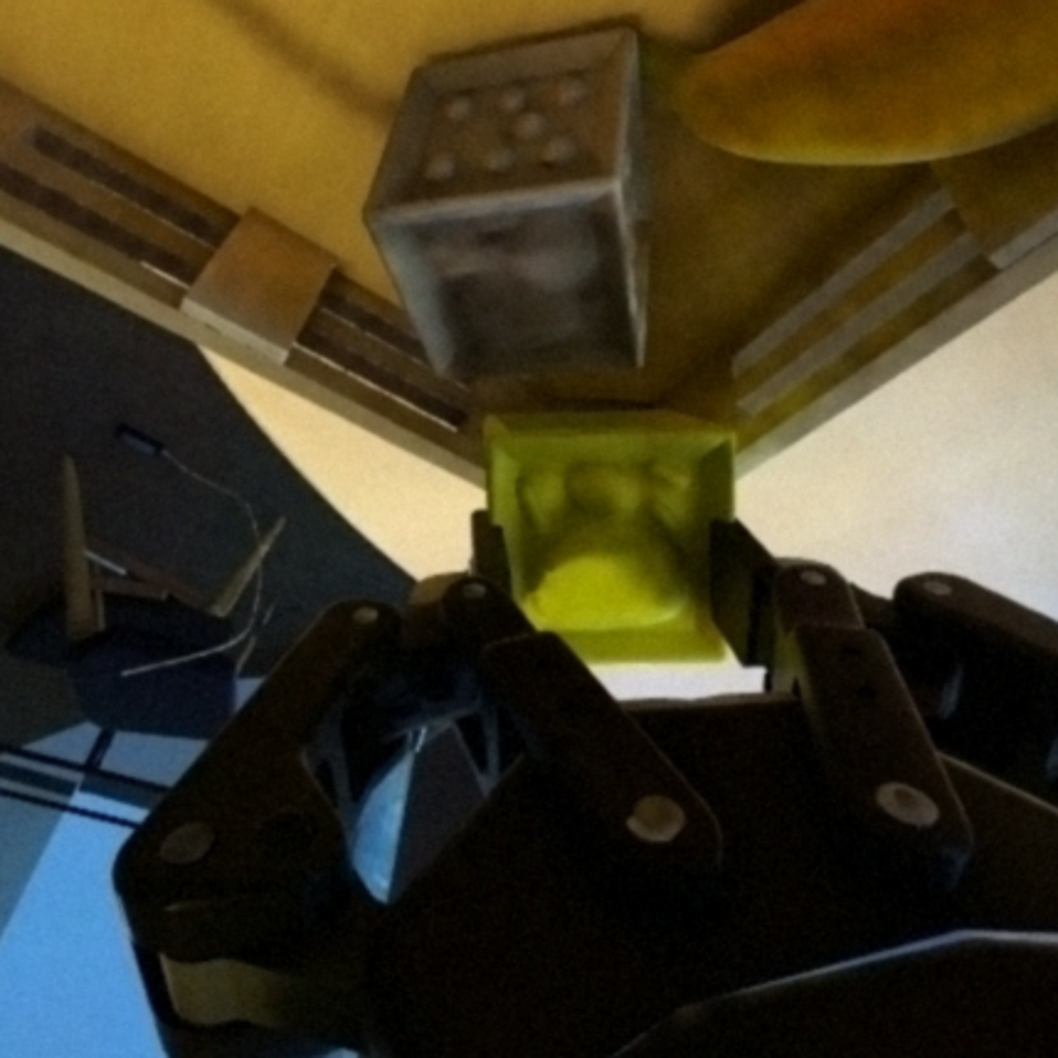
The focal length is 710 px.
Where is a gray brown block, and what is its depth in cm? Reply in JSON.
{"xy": [553, 220], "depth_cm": 14.3}
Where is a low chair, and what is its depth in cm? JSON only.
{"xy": [200, 701], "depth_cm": 189.2}
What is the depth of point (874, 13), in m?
0.134
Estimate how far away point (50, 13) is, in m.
0.186
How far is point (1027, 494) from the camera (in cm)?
26.4
